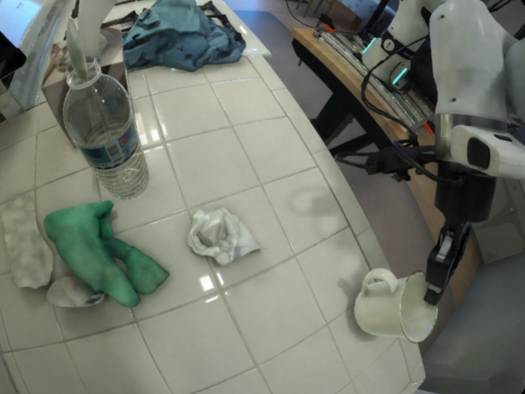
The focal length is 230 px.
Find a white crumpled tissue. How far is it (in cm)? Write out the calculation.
Pixel: (238, 241)
Edges: (195, 212), (238, 258)
Size in the image = sqrt((238 - 195)**2 + (258 - 212)**2) = 63 px
True size ~ 7.3 cm
Depth = focal length * true size / size in the image = 230 * 7.3 / 63 = 26.7 cm
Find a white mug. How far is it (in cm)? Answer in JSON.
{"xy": [388, 317], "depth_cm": 20.9}
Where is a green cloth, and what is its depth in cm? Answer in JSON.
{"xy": [87, 252], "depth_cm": 21.1}
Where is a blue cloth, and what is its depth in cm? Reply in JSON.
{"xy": [161, 41], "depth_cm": 35.8}
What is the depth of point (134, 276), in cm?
23.5
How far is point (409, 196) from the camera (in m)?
1.697
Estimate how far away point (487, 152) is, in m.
0.105
